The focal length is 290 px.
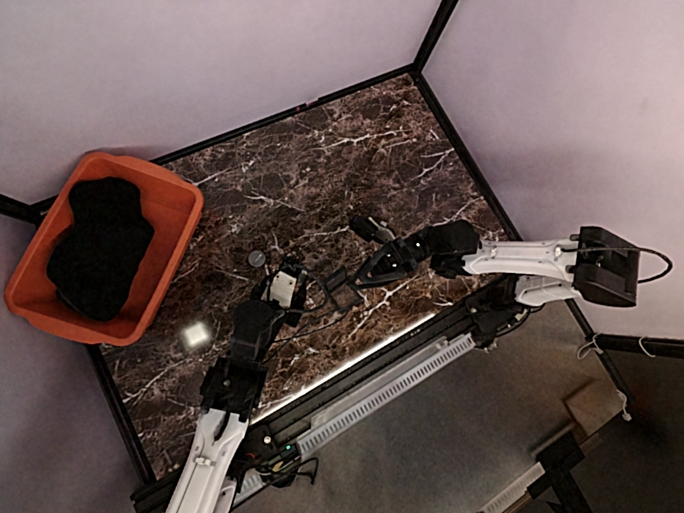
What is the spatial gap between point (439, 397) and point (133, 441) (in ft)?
2.511

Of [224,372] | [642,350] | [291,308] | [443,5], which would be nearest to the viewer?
[224,372]

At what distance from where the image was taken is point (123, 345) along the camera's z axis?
608mm

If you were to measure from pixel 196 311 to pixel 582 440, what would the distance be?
1.098m

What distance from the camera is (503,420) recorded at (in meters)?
0.794

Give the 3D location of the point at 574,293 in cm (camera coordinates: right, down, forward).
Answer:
(42.4, 6.8, 53.7)

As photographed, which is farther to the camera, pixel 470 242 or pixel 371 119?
pixel 371 119

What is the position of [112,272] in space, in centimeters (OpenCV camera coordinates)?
(-50.8, 3.6, 65.2)

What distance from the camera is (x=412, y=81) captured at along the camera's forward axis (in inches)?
37.49

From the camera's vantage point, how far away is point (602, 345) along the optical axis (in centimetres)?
82.9

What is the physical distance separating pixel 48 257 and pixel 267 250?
1.531 ft

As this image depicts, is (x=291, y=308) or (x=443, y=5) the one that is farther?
(x=443, y=5)

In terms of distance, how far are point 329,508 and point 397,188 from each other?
842 millimetres

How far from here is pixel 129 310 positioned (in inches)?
28.10

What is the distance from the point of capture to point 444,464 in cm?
75.2

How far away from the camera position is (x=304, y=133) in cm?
86.6

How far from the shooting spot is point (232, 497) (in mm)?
530

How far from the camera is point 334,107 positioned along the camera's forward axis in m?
0.895

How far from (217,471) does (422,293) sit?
2.047 ft

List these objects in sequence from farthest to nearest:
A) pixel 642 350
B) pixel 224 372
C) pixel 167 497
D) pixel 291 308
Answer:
pixel 642 350
pixel 167 497
pixel 291 308
pixel 224 372

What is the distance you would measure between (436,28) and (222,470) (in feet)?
3.663

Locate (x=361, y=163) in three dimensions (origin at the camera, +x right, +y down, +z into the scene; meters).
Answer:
(0.058, -0.275, 0.875)

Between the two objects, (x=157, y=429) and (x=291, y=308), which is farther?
(x=157, y=429)
